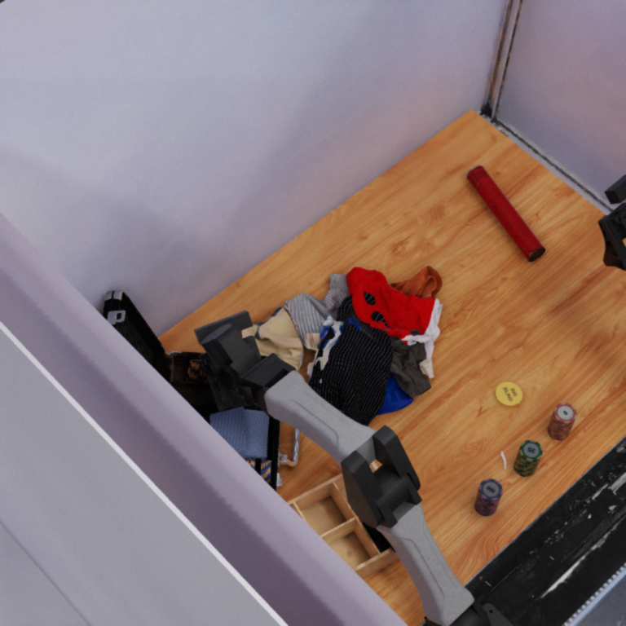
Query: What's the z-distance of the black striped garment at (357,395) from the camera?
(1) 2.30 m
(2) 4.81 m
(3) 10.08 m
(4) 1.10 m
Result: (1)
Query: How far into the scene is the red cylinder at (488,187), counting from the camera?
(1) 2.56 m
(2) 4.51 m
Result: (1)
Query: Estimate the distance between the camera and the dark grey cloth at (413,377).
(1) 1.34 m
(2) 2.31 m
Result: (2)
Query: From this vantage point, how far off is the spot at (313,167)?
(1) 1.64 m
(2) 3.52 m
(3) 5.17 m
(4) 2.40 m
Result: (4)
